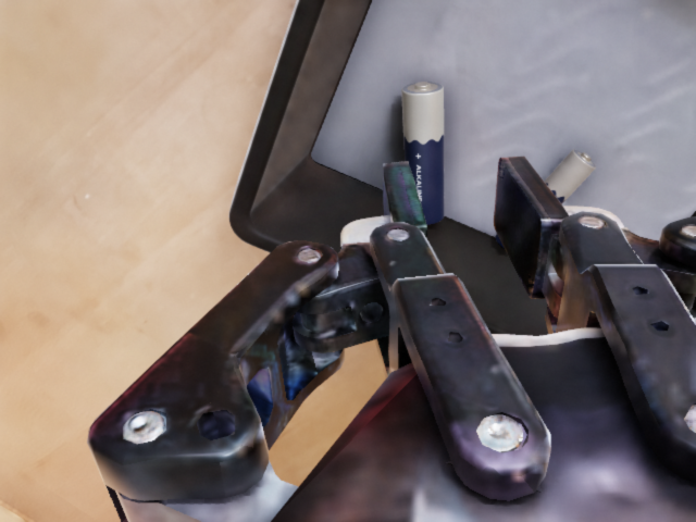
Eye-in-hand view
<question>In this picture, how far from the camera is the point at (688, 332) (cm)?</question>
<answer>Approx. 8.7 cm.</answer>
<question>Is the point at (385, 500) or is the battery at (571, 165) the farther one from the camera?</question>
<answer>The battery at (571, 165).</answer>
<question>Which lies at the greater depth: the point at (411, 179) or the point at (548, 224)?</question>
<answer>The point at (411, 179).</answer>
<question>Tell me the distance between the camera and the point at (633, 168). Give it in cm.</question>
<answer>Approx. 21.8 cm.</answer>
